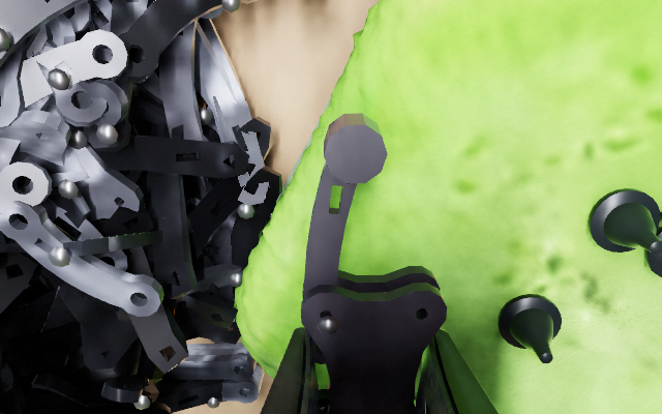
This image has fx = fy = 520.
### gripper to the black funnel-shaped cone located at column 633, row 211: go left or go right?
right

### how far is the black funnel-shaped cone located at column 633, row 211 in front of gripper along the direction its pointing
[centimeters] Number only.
2.1

